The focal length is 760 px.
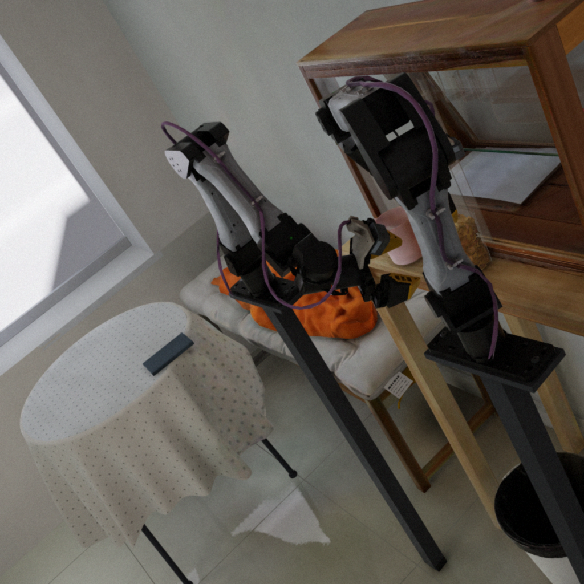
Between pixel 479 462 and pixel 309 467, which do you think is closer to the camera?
pixel 479 462

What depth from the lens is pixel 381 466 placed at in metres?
1.91

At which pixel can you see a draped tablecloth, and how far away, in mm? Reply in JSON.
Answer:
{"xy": [102, 433], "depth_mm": 2109}

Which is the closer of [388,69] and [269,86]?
[388,69]

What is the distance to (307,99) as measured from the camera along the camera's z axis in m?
2.15

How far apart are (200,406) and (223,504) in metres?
0.69

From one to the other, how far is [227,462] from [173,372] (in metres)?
0.31

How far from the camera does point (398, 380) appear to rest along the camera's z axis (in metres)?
2.12

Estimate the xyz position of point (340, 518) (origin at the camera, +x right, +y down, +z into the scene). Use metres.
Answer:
(0.155, 0.727, 2.430)

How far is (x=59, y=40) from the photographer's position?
108.82 inches

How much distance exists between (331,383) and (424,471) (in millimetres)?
738

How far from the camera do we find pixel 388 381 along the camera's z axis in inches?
83.33

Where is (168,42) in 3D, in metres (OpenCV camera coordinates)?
(-0.426, -0.862, 2.617)

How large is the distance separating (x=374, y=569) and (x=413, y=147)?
1.65 metres

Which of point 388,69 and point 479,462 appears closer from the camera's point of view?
point 388,69

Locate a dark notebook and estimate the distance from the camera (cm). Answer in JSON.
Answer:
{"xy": [179, 345], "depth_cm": 221.9}

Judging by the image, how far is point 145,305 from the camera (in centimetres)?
258.7

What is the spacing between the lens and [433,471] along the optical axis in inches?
92.39

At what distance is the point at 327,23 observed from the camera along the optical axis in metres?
1.84
